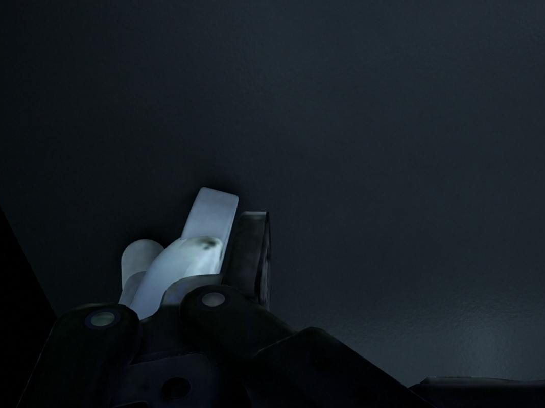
measured distance the point at (67, 144) to the point at (284, 275) (inches): 6.9
closer one (the point at (173, 251), the point at (469, 286)): point at (173, 251)
Distance (the point at (47, 176), the point at (469, 286)) (inches): 12.0
true distance the point at (173, 251) to the point at (70, 34) (inches): 6.3
the point at (70, 34) range from camera (inches): 16.5
